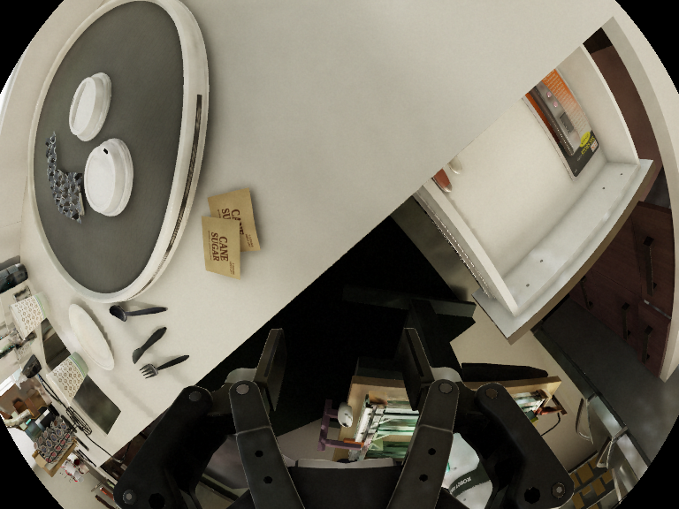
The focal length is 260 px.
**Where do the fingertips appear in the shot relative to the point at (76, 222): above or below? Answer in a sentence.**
In the shot, the fingertips are below the point at (76, 222).

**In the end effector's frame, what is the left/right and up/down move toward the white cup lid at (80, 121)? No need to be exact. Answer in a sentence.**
It's 13 inches left and 7 inches up in the gripper's frame.

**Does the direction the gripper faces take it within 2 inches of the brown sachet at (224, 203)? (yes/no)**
No.

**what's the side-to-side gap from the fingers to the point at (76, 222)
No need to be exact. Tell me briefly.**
Roughly 15 inches left.

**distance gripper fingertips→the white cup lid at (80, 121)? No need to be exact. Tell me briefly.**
15 inches in a straight line.

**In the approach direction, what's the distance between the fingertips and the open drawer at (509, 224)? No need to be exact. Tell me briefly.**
10 inches ahead.

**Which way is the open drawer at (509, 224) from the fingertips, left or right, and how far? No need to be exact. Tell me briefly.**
Roughly 11 inches right.

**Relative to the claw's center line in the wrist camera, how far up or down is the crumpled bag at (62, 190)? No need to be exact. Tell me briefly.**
Estimate: 4 inches up.

